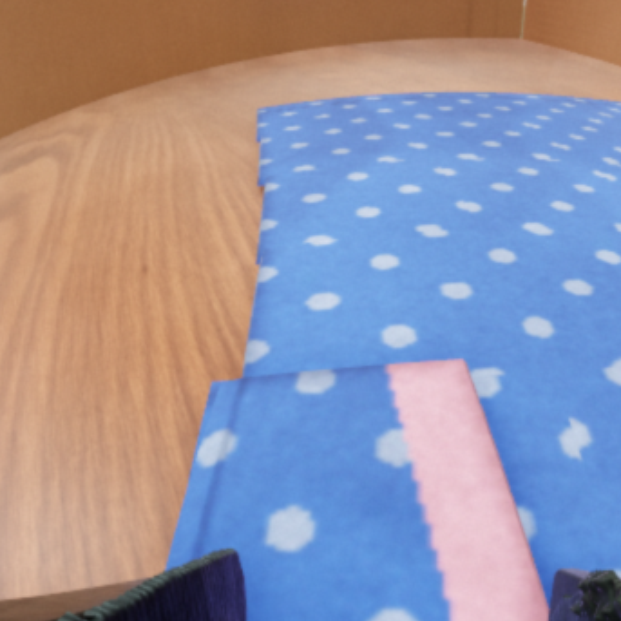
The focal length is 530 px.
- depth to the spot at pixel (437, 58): 0.50 m
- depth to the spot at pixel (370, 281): 0.15 m
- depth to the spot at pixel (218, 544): 0.08 m
